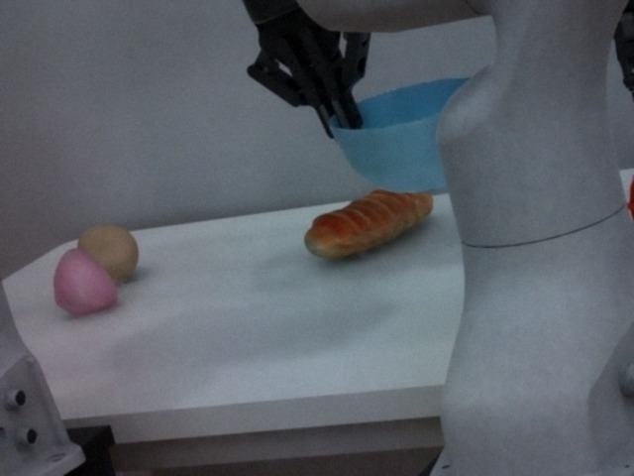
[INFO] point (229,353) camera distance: 6.4 feet
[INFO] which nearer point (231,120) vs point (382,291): point (382,291)
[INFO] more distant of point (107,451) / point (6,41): point (6,41)
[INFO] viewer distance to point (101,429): 5.9 feet
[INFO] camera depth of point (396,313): 6.4 feet
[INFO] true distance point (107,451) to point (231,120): 2.3 feet
